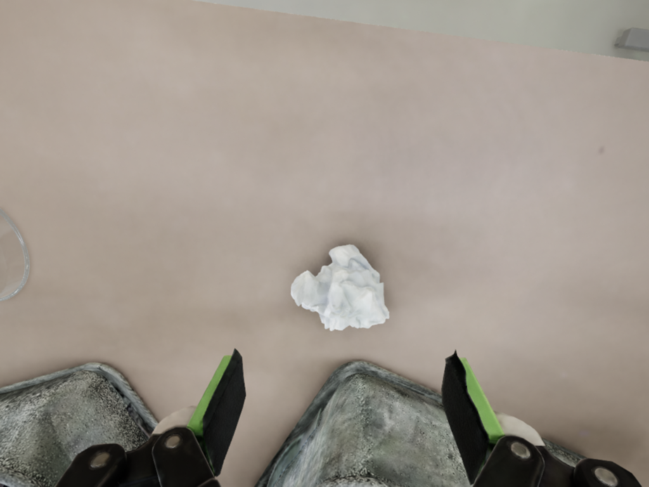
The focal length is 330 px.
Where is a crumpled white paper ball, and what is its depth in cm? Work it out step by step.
Location: (335, 297)
Endpoints: (321, 268), (368, 327)
Size in the image = √((368 - 321)² + (327 - 268)²) = 75 px
Physical size ≈ 4.8 cm
Depth = focal length × physical size / size in the image = 330 × 4.8 / 75 = 21.1 cm
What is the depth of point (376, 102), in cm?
19.6
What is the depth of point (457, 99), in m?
0.193
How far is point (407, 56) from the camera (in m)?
0.187
